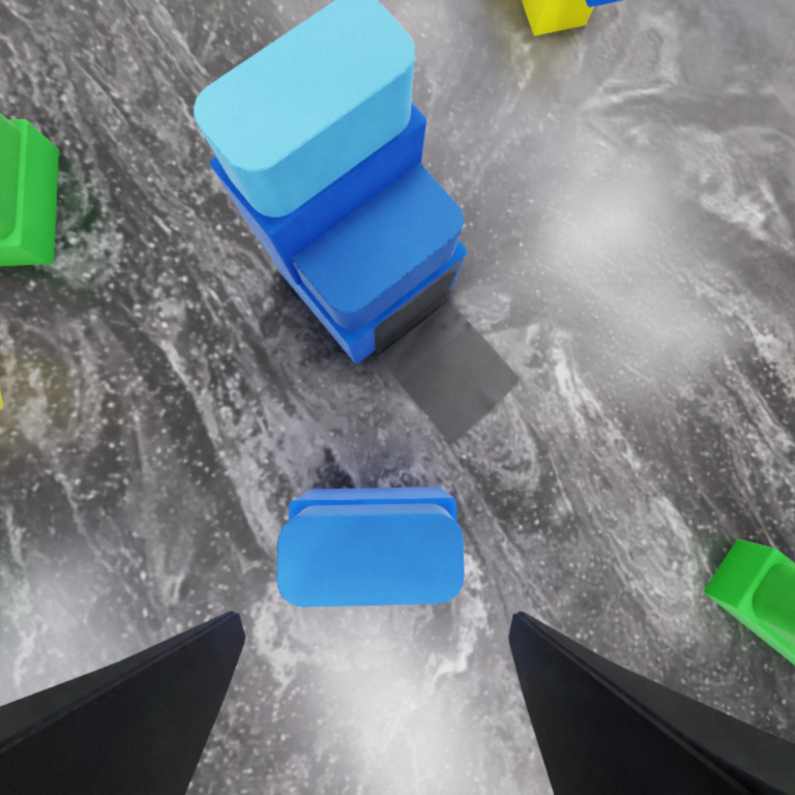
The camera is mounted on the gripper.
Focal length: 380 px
the narrow blue toy block at <366, 541> distance (gripper tips): 2.4 centimetres
the big blue toy block at <408, 270> depth from viewpoint: 13.4 centimetres
lateral correction for the big blue toy block at <408, 270>: 0.9 centimetres right
